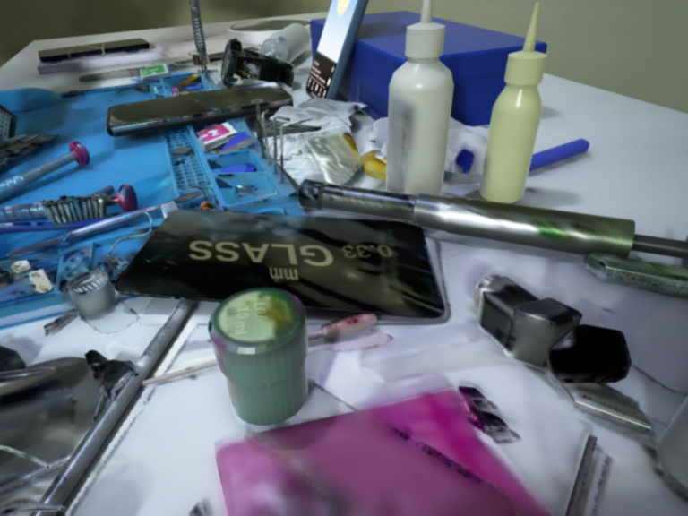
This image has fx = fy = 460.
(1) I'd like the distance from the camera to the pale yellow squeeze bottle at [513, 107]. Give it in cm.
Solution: 25.3cm.
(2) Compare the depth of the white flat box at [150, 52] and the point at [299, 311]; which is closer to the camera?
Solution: The point at [299, 311].
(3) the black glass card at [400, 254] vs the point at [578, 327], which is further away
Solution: The black glass card at [400, 254].
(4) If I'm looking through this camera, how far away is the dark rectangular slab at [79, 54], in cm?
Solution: 67.7cm.
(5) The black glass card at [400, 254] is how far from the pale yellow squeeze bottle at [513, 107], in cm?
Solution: 10.3cm.
